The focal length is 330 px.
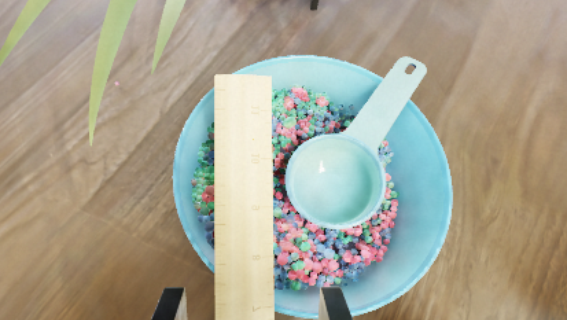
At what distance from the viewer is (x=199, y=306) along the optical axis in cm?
23.6

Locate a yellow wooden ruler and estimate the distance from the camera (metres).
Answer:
[247,278], 0.171 metres

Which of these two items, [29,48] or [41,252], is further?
[29,48]

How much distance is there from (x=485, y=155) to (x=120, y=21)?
30.3 centimetres

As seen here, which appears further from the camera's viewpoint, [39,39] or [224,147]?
[39,39]

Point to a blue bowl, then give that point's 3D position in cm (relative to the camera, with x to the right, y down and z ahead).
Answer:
(418,168), at (9.2, 0.5, 23.9)

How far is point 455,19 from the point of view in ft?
1.204

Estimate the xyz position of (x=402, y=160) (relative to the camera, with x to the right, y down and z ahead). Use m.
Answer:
(0.085, 0.000, 0.250)

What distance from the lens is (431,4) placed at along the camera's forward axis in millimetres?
373

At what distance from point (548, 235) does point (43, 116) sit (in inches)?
16.98

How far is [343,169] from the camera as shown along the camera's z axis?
0.242m

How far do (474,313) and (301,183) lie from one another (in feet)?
0.510

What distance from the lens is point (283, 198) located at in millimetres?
239

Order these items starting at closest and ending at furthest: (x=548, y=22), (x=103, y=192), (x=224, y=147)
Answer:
(x=224, y=147) < (x=103, y=192) < (x=548, y=22)

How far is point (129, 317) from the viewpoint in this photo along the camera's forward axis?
228mm

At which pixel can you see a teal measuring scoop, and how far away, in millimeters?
[353,191], 237 millimeters

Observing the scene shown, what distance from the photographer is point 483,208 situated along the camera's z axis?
0.286m

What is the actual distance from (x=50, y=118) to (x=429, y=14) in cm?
39.0

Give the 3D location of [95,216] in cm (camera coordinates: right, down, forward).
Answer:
(-14.7, 4.4, 25.1)

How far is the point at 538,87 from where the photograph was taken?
341 mm
